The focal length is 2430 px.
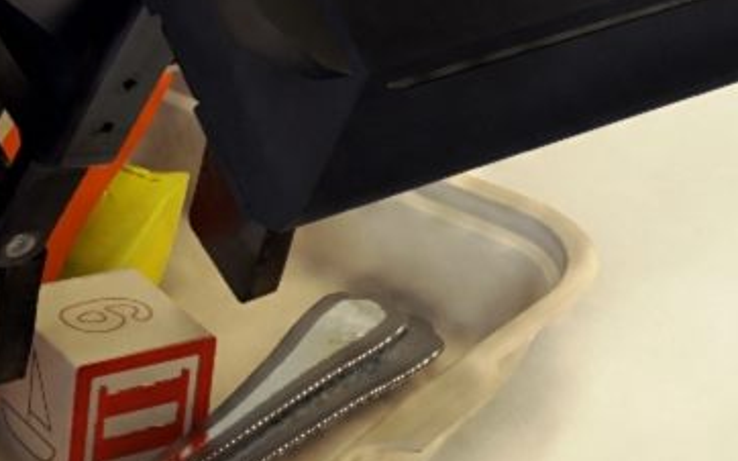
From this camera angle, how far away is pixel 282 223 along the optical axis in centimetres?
24.1

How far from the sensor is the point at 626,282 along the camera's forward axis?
1.683 ft

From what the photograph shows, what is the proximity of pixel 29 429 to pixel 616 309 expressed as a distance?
0.424 ft

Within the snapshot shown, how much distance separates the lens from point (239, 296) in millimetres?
439

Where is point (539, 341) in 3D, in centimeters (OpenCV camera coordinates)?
(3.5, 2.3, 49.5)

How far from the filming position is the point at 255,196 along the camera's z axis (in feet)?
0.802

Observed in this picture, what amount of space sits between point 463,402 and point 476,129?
188mm

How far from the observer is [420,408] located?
42.6 cm

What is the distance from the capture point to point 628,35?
0.825ft

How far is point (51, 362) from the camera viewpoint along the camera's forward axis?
43.6 centimetres

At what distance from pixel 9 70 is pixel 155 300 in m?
0.095

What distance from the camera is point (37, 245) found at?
15.10 inches

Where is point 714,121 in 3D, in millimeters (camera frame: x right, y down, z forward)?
(81, -26, 566)

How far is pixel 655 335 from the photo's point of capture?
0.499 meters

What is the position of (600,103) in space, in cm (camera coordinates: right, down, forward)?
(2.4, -1.3, 25.3)
